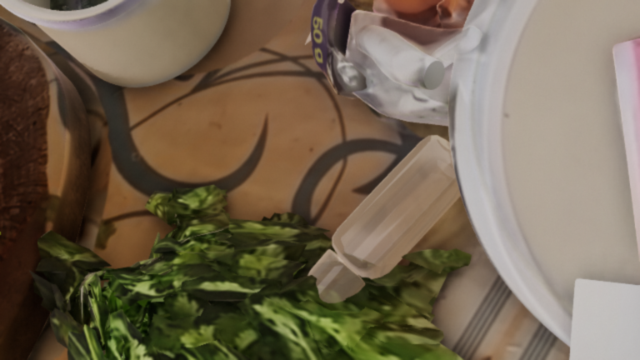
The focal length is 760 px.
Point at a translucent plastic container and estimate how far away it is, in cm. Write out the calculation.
Position in the image: (424, 177)
Edge pixels: (319, 297), (451, 156)
Size in pixels = √((451 − 319)² + (297 − 156)²) = 193 px
Physical size ≈ 10.8 cm
Depth = focal length × physical size / size in pixels = 760 × 10.8 / 193 = 42.5 cm
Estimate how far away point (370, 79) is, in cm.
46.9
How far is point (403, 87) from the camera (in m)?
0.465
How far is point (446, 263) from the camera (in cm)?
44.2
